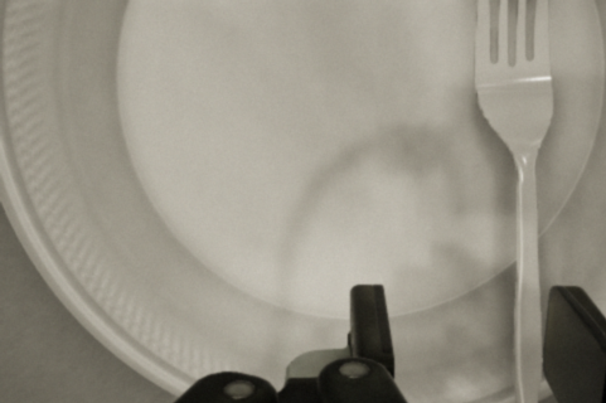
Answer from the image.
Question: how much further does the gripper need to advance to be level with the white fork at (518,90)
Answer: About 8.6 cm along the axis.

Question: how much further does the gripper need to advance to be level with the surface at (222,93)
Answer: About 8.9 cm along the axis.

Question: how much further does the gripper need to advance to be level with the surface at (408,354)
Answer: About 7.8 cm along the axis.

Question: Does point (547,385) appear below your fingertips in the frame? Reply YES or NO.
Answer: YES.

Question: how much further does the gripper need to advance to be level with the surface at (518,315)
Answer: About 6.2 cm along the axis.

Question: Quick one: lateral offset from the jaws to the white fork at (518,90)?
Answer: Best guess: 2.8 cm right.

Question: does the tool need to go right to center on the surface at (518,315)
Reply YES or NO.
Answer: YES.

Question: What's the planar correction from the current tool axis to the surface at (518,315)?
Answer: Shift 2.8 cm right and 2.7 cm down.

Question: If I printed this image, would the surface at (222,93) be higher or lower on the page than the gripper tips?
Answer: In the image, the surface at (222,93) appears higher than the gripper tips.

